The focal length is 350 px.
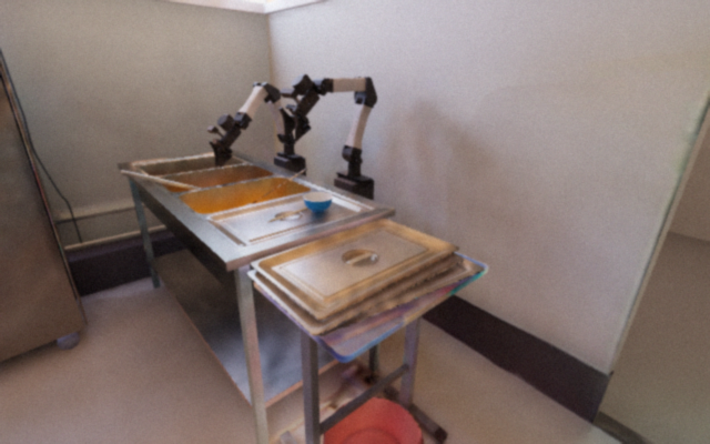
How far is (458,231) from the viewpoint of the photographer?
1.664m

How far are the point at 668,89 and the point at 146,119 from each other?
8.199 ft

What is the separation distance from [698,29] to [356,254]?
1.093m

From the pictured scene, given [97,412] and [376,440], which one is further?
[97,412]

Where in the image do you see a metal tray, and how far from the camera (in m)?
(214,201), 1.593 m

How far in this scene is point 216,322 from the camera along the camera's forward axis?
162.0cm

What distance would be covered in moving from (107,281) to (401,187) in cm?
188.1

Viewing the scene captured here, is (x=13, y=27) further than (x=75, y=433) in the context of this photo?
Yes

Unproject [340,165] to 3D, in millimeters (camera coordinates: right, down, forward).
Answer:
(-95, -355, 2238)

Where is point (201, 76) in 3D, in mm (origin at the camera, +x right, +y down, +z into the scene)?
(-1009, -958, 2321)

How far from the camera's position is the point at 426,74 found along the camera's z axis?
1597 millimetres

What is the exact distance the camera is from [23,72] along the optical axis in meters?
1.786

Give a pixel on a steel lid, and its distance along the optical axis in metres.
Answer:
[242, 222], 1.235 metres

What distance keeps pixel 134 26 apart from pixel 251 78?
0.735 meters

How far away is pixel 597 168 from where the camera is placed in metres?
1.179

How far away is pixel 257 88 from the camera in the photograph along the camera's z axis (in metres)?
1.839

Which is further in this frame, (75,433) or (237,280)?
(75,433)

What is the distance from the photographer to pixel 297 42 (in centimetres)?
226.7

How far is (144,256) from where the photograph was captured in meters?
2.280
